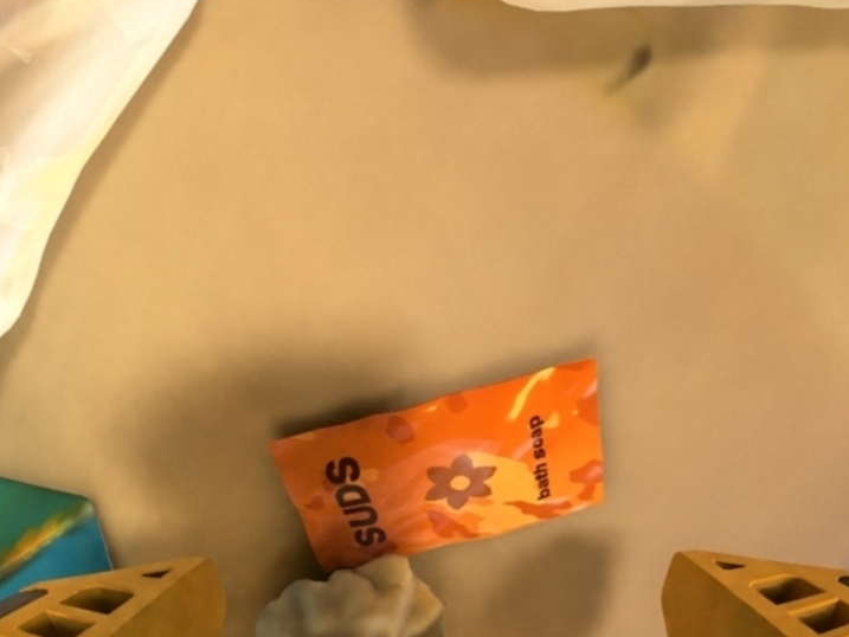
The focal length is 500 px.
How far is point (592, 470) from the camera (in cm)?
11.9
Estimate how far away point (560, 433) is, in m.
0.115
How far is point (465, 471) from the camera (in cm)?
11.7
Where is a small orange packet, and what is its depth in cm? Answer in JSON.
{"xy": [385, 500], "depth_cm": 12.2}
